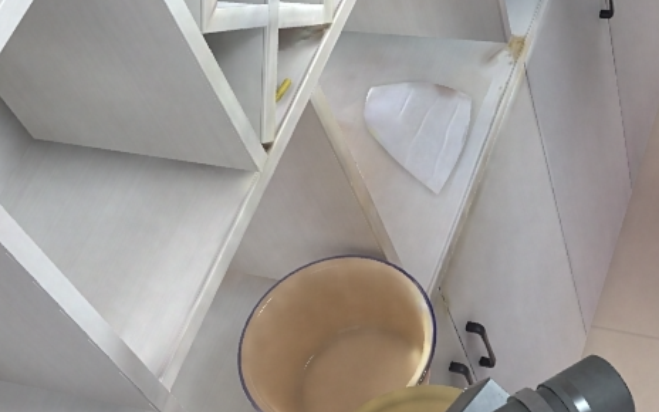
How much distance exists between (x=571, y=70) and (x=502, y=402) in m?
1.032

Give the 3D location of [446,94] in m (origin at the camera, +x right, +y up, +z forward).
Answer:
(0.164, 0.155, 1.634)

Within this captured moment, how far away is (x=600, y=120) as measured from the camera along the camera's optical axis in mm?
2111

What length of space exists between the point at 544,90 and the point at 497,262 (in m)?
0.283

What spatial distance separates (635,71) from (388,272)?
115.0 cm

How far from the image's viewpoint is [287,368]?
1.416 meters

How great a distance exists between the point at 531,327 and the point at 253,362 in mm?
711

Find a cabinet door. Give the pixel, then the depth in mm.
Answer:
[565,40], 1839 mm

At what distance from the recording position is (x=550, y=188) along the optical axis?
6.185ft

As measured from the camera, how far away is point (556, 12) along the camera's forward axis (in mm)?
1769

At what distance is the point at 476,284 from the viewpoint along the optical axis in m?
1.622

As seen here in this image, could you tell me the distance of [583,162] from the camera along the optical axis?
80.61 inches

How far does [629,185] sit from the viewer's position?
242.0cm

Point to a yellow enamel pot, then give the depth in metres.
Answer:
(371, 314), 1.431 metres

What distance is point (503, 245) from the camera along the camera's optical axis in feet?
5.599

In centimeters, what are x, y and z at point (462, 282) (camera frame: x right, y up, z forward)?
(18.0, -10.3, 156.6)

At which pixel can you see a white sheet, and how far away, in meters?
(436,129), 1.601 meters
